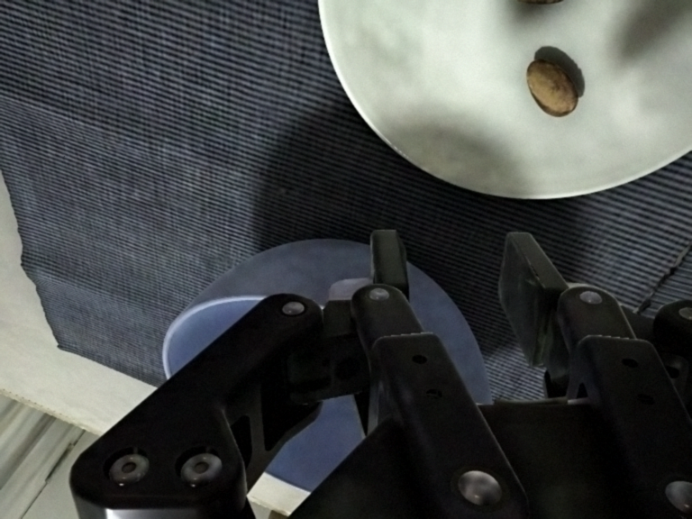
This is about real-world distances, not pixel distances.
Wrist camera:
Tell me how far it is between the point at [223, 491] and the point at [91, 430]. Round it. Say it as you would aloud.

Fifty-four centimetres

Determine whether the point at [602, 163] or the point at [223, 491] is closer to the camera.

The point at [223, 491]

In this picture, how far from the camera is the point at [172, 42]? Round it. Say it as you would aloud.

Twenty-four centimetres

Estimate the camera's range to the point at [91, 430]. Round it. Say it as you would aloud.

Fifty-four centimetres

